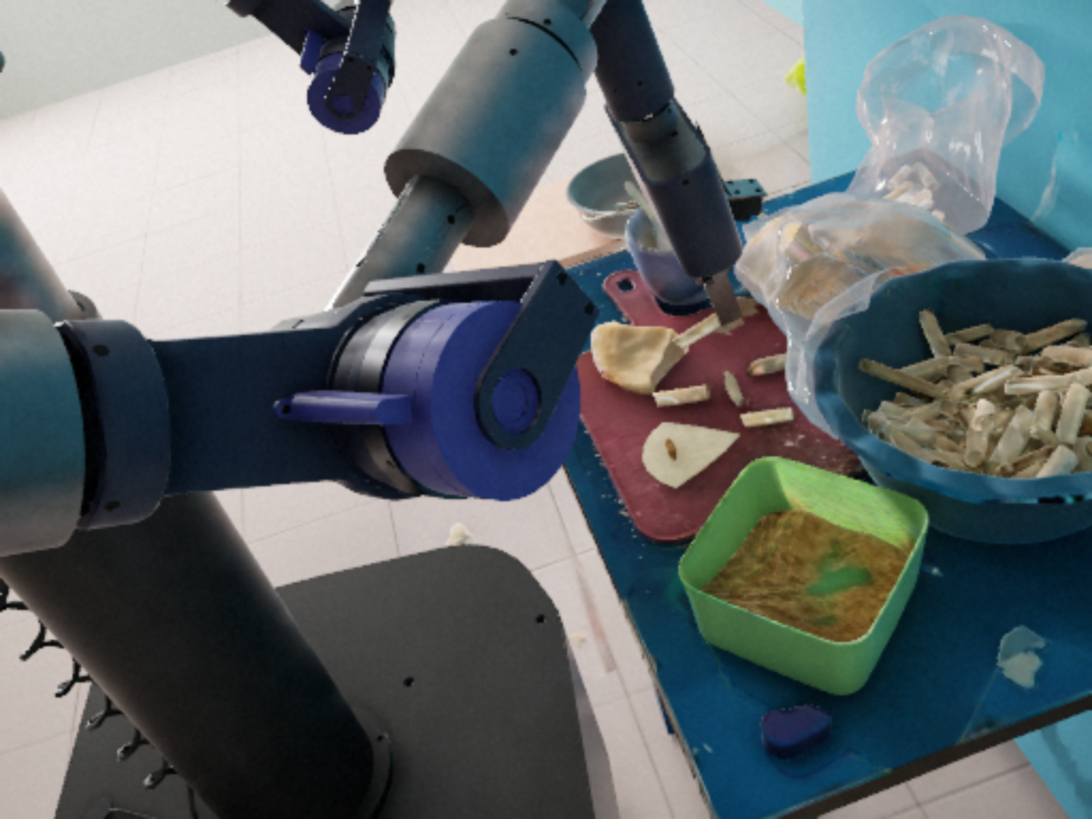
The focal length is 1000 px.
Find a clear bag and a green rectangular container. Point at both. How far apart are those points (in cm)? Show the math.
Clear bag: pixel (924, 99), depth ≈ 94.7 cm
Green rectangular container: pixel (830, 670), depth ≈ 57.7 cm
Offset in the image plane ≈ 48.7 cm
Depth offset = 94.7 − 57.7 = 37.0 cm
Straight-line distance = √(offset in the image plane² + depth offset²) = √(48.7² + 37.0²) = 61.2 cm
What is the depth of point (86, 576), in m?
0.70
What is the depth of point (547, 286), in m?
0.37
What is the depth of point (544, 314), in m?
0.37
